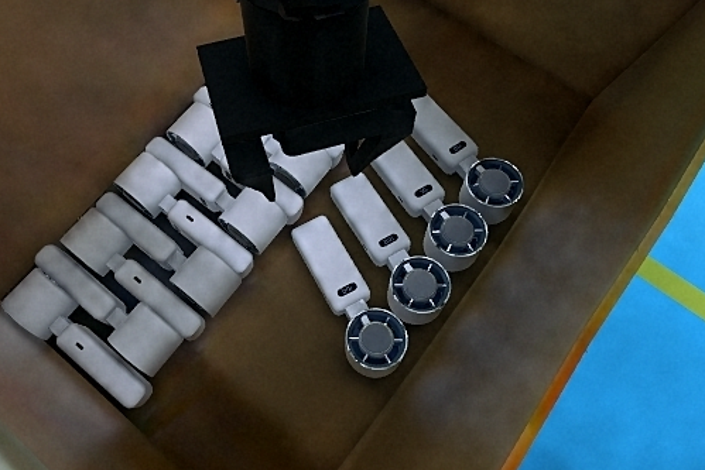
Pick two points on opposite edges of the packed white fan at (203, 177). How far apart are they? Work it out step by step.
Real size ≈ 16.8 cm
Edge pixels: (155, 137), (274, 237)
Apparent size = √((274 - 155)² + (237 - 137)²) = 155 px
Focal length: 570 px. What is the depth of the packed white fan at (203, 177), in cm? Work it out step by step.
Depth = focal length × real size / apparent size = 570 × 16.8 / 155 = 61.8 cm
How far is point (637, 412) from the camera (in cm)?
82.6
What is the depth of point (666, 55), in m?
0.46
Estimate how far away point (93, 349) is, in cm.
53.3
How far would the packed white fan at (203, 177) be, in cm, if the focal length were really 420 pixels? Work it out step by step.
Depth = focal length × real size / apparent size = 420 × 16.8 / 155 = 45.5 cm
